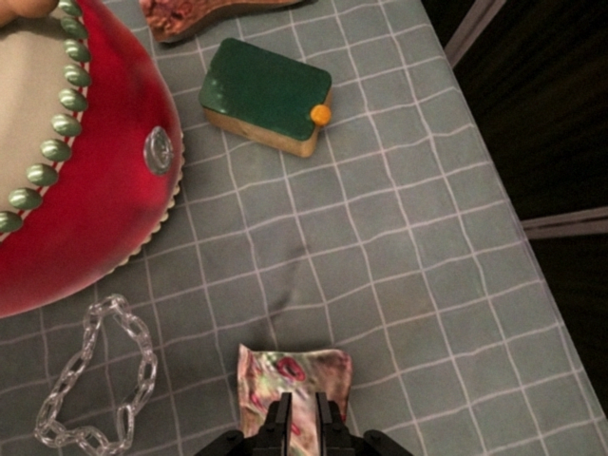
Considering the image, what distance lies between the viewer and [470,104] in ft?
2.120

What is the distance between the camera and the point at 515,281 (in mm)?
226

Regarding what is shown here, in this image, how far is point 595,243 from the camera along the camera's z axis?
0.440 metres

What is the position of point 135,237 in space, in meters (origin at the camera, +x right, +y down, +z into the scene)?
(-0.120, 0.007, 0.180)

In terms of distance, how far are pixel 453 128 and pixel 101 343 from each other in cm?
37.6

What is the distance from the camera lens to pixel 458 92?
0.251m

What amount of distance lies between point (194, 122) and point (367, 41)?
19.3 cm

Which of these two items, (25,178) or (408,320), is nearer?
(25,178)

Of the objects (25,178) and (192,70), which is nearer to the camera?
(25,178)

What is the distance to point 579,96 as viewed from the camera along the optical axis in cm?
40.8

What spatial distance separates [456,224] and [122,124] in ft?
0.866

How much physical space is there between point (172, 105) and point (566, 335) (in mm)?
378

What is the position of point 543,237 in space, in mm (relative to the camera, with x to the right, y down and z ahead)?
(509, 21, 536)

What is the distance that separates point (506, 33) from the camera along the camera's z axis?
52.4cm

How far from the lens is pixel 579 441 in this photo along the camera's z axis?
21.0 cm

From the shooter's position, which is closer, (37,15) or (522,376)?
(37,15)

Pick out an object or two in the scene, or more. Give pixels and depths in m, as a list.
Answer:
- clear plastic chain [97,312]: 0.212 m

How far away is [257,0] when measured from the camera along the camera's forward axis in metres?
0.249
